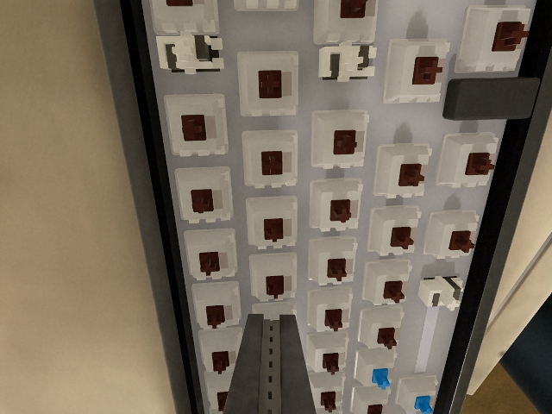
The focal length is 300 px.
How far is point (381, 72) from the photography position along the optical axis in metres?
0.080

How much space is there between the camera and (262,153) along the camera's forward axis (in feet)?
0.256

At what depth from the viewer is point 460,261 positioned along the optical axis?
104 mm

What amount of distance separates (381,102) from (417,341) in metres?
0.090

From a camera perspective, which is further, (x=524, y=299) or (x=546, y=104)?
(x=524, y=299)

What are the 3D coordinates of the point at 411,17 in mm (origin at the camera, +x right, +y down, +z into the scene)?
(34, -47, 75)

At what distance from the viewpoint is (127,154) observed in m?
0.077

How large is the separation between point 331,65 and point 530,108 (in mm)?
55

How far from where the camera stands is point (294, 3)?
69mm

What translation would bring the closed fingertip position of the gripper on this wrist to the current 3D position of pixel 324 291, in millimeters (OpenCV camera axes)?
(18, -16, 9)

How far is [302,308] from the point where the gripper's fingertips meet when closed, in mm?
18

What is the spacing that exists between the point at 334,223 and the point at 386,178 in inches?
0.76

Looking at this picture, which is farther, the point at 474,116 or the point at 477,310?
the point at 477,310

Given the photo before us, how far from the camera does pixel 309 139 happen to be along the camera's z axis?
0.084 m

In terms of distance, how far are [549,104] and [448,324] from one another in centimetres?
7.9

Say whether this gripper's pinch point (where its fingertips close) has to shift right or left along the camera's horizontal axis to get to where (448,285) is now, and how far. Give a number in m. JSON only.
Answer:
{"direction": "right", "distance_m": 0.059}

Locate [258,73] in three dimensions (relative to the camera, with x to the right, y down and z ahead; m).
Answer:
(-0.004, -0.031, 0.071)

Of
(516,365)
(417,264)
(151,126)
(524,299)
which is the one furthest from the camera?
(516,365)

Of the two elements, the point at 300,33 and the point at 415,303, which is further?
the point at 415,303

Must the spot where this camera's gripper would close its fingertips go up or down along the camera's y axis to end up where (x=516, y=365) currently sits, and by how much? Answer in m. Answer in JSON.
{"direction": "down", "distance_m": 0.199}

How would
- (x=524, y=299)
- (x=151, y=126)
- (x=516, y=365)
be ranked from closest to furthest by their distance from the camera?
(x=151, y=126), (x=524, y=299), (x=516, y=365)

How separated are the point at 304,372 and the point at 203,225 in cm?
4.8

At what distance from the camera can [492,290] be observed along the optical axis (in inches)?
4.01

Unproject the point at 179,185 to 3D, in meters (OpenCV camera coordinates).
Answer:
(-0.025, -0.006, 0.080)

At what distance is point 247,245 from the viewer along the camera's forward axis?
0.095 meters

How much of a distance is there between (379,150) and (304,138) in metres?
0.022

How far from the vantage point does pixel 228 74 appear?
0.077 m
